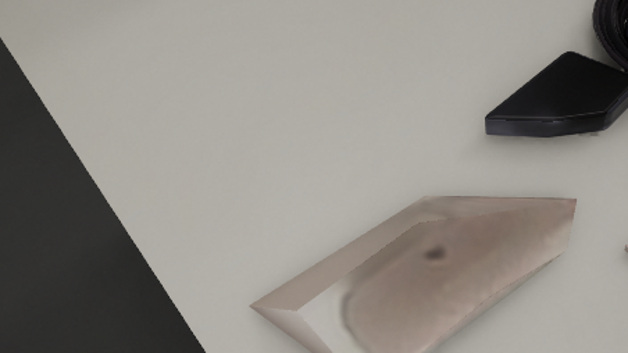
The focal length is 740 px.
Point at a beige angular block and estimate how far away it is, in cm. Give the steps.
Location: (438, 263)
Endpoints: (309, 351), (556, 197)
Span in pixels = √((556 − 309)² + (351 − 197)²) = 291 px
True span ≈ 16.4 cm
Depth = focal length × true span / span in pixels = 740 × 16.4 / 291 = 41.7 cm
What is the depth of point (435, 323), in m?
0.40
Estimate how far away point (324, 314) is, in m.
0.41
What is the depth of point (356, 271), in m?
0.41
